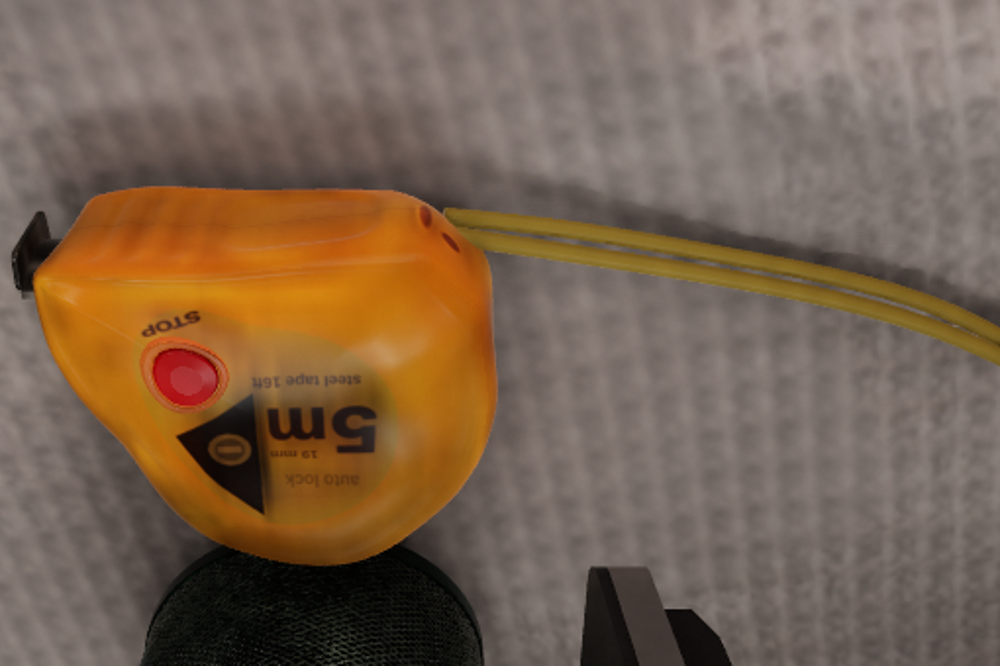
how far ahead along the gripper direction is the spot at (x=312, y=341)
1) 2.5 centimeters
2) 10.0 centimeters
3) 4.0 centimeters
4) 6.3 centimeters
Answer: 3
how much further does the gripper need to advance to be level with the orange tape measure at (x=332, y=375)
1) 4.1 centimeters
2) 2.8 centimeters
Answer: 1
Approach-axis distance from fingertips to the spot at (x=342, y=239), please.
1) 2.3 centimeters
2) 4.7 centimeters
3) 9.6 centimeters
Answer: 2
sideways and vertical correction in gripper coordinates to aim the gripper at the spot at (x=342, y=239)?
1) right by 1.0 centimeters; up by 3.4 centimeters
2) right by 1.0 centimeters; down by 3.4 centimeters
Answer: 1
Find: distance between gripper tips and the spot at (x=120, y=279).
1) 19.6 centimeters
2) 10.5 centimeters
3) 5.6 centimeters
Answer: 3
